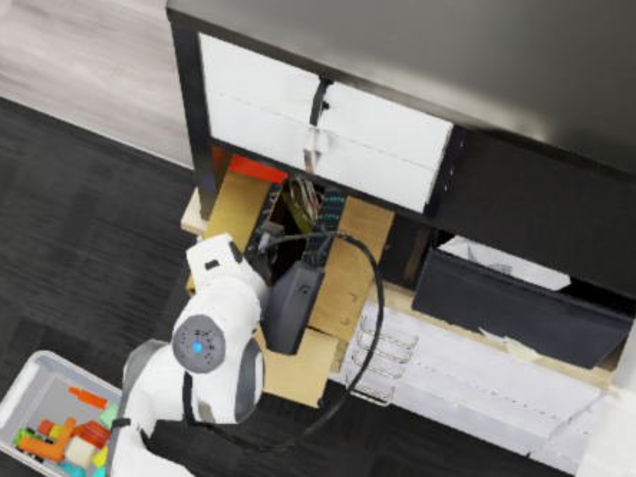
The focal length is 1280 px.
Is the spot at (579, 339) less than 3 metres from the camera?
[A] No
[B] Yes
B
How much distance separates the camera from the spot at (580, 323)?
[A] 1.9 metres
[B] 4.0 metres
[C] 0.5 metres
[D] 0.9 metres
A
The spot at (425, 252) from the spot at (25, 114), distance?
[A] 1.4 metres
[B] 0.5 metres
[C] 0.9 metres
A
